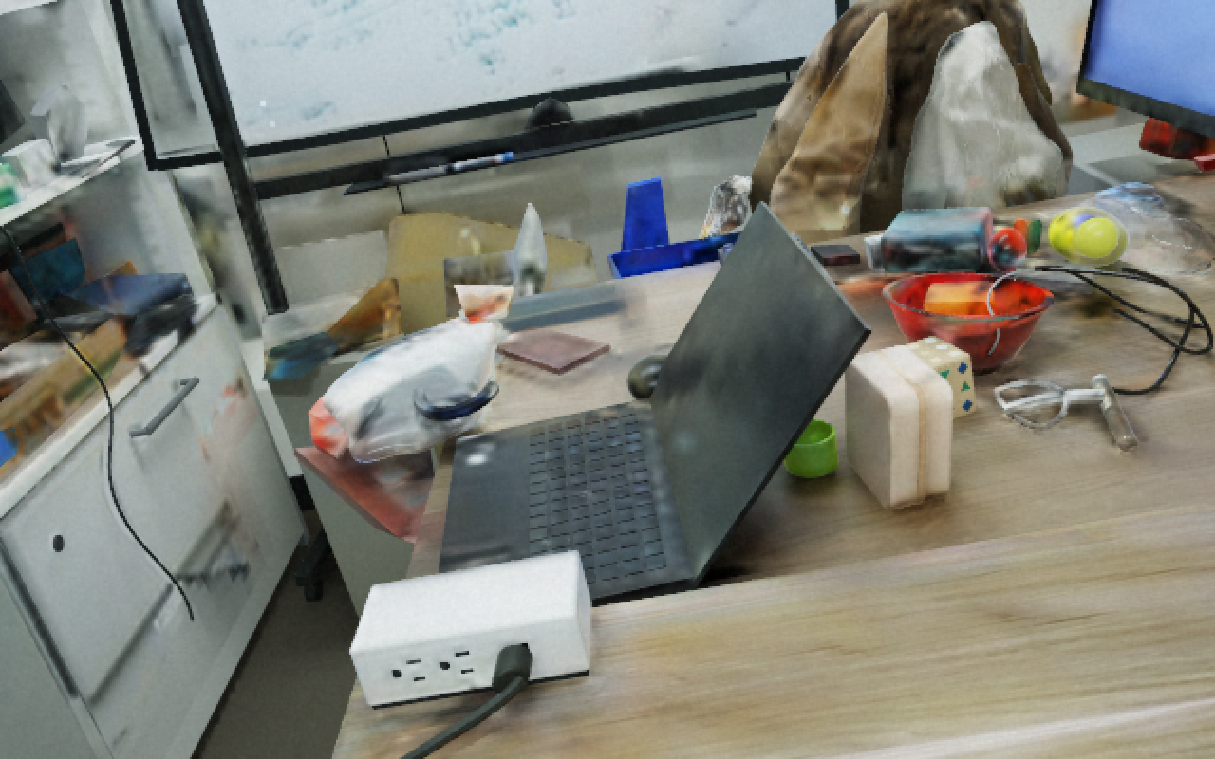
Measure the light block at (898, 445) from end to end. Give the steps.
True size ≈ 12.9 cm
Opposite edges: (898, 345), (898, 508)
Apparent size = 508 - 345 = 163 px
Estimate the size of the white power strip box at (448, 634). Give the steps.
True size ≈ 14.7 cm
Opposite edges: (349, 651), (590, 611)
Apparent size = √((590 - 349)² + (651 - 611)²) = 244 px
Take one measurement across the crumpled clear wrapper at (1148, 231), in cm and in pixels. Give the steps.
True size ≈ 6.3 cm
Opposite edges: (1137, 265), (1156, 207)
Apparent size = √((1156 - 1137)² + (265 - 207)²) = 61 px
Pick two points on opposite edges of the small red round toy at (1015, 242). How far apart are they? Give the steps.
True size ≈ 7.1 cm
Opposite edges: (991, 265), (1040, 220)
Apparent size = √((1040 - 991)² + (265 - 220)²) = 67 px
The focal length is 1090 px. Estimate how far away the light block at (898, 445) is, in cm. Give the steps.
Depth = focal length × true size / apparent size = 1090 × 12.9 / 163 = 86.3 cm
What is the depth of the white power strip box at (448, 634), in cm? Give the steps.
Depth = focal length × true size / apparent size = 1090 × 14.7 / 244 = 65.7 cm
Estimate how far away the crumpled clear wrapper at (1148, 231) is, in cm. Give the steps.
Depth = focal length × true size / apparent size = 1090 × 6.3 / 61 = 112.6 cm
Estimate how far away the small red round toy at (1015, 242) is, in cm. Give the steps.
Depth = focal length × true size / apparent size = 1090 × 7.1 / 67 = 115.5 cm
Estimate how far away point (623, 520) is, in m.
0.86
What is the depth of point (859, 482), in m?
0.88
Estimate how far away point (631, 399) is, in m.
1.11
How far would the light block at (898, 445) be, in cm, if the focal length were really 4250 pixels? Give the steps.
Depth = focal length × true size / apparent size = 4250 × 12.9 / 163 = 336.3 cm
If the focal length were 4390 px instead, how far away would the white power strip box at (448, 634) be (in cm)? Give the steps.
Depth = focal length × true size / apparent size = 4390 × 14.7 / 244 = 264.5 cm
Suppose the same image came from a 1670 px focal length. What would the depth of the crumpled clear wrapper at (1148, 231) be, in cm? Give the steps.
Depth = focal length × true size / apparent size = 1670 × 6.3 / 61 = 172.5 cm
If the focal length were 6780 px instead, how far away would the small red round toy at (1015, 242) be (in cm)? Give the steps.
Depth = focal length × true size / apparent size = 6780 × 7.1 / 67 = 718.5 cm
